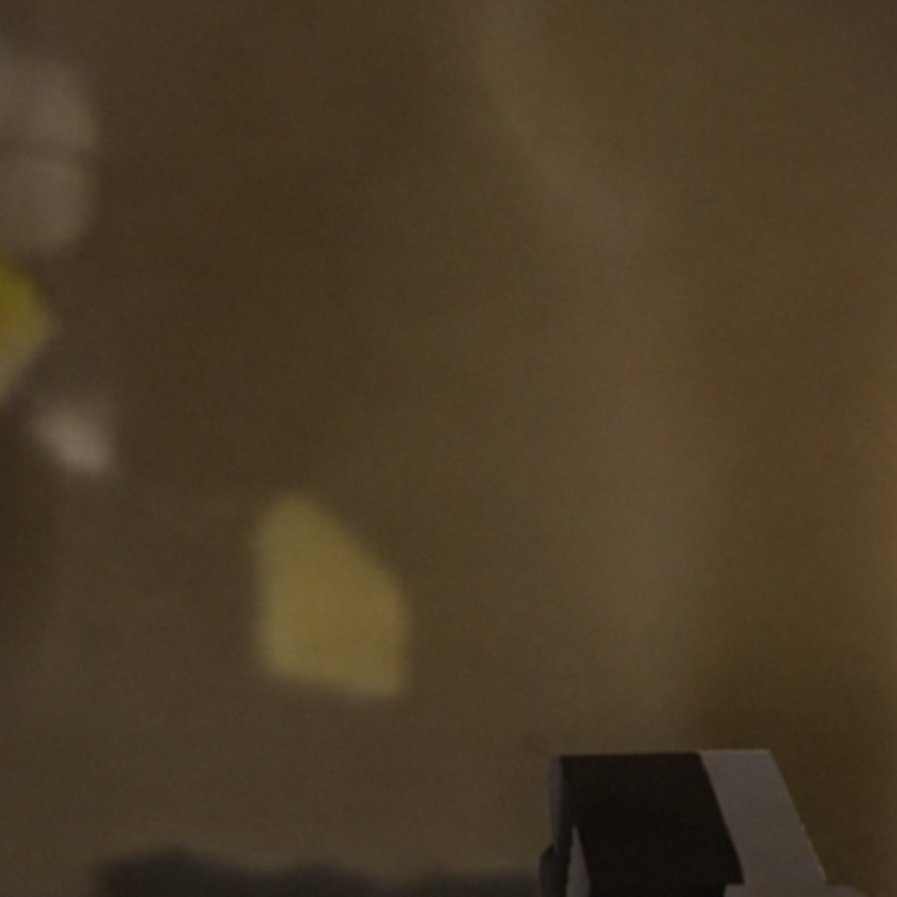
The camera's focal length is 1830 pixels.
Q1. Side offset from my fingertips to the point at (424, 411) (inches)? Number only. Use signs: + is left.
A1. -0.8

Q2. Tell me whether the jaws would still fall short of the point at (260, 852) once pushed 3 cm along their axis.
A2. No.

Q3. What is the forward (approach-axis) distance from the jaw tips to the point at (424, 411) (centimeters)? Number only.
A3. 2.5

